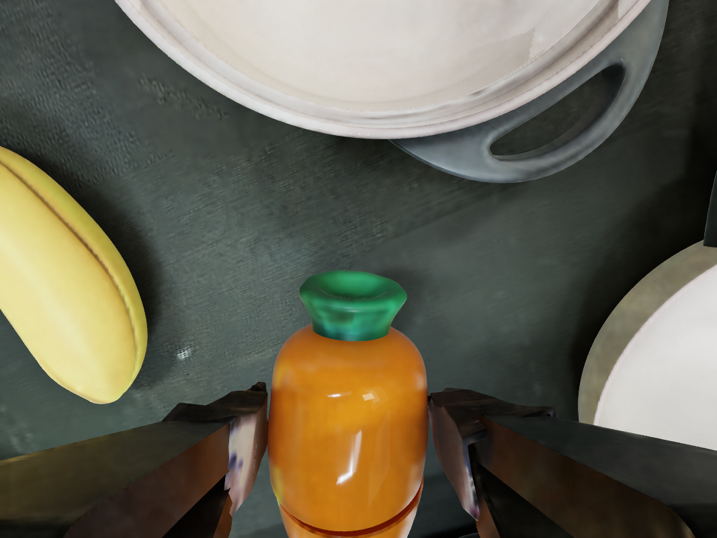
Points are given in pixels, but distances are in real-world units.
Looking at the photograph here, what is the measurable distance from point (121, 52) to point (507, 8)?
106mm

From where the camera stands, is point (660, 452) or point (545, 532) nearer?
point (660, 452)

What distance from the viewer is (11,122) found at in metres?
0.145

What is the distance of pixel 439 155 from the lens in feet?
0.348

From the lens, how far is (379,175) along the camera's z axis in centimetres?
15.5

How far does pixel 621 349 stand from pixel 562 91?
78 mm

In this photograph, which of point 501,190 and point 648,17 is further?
point 501,190

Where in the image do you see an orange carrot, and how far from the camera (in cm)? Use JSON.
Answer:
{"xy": [367, 374], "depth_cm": 9.6}

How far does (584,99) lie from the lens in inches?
5.93

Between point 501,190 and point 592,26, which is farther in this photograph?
point 501,190

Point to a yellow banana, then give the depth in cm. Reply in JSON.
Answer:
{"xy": [50, 243], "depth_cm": 12.7}

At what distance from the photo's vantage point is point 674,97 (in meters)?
0.152

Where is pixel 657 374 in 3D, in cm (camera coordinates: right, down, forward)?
(10.1, 3.6, 17.8)

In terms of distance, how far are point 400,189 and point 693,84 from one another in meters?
0.088

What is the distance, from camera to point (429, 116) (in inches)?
4.05

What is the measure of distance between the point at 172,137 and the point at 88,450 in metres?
0.105

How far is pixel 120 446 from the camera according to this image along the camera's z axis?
0.070m

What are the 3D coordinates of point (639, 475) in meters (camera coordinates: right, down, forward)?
(0.030, 0.022, 0.056)

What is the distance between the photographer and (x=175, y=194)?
15.4 cm
